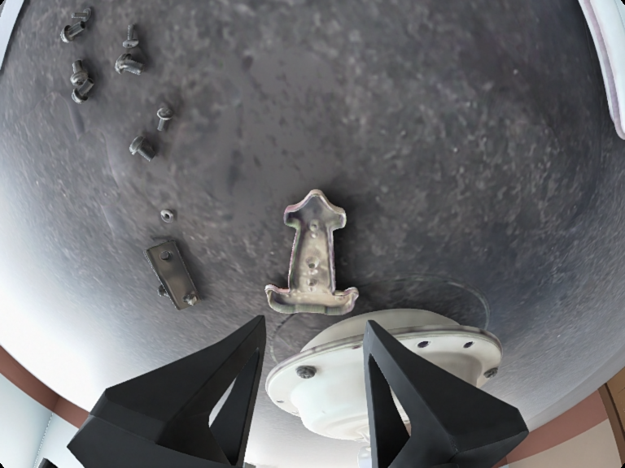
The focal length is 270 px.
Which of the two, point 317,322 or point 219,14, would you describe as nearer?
point 219,14

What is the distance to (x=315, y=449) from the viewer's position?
62.3cm

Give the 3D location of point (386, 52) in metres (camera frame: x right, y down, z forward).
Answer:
(0.031, -0.078, 0.093)

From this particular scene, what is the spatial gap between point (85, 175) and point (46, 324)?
425mm

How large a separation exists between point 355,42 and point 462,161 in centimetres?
7.9

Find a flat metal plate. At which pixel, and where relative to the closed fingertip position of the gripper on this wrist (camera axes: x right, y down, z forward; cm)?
(172, 268), offset (-9.6, -1.8, 5.4)

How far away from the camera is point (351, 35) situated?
0.09m

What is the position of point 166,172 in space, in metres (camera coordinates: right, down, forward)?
(-0.081, -0.034, 0.130)

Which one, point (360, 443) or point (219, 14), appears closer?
point (219, 14)

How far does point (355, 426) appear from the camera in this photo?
148 millimetres

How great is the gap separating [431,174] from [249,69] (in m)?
0.10

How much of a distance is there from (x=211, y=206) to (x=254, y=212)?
0.03 m

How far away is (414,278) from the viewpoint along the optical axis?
16.9cm

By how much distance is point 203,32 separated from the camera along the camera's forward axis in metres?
0.09

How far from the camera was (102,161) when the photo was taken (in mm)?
124

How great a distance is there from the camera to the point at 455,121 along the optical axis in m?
0.11

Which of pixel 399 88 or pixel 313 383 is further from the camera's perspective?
pixel 313 383

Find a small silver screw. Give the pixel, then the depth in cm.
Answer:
(133, 67), 8.9 cm

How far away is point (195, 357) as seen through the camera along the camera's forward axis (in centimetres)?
6.2

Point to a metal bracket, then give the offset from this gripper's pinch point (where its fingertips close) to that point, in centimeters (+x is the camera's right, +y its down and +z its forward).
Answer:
(315, 207), offset (0.0, -5.5, 2.6)
